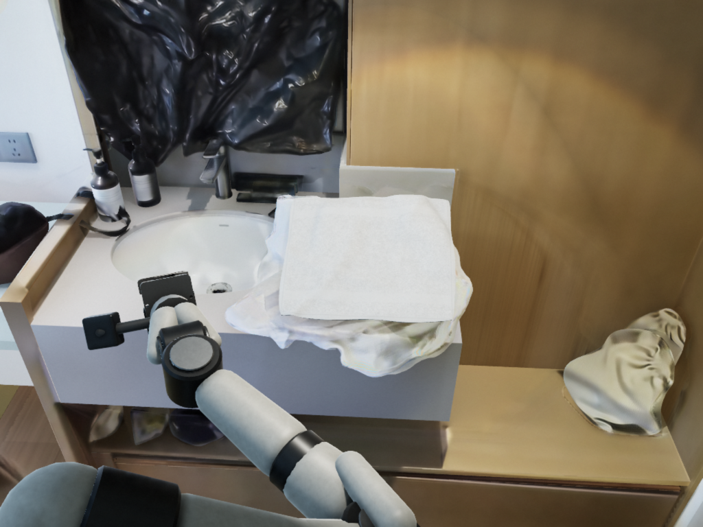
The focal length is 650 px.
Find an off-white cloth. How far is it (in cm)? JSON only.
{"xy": [609, 376], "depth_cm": 157.1}
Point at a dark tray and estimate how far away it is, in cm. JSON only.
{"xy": [246, 180], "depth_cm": 161.4}
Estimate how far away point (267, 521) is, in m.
0.50
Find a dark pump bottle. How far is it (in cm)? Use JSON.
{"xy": [104, 191], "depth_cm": 146.2}
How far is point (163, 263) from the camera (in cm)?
156.6
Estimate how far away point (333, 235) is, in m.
1.24
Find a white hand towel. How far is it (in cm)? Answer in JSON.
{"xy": [388, 256], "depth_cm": 122.0}
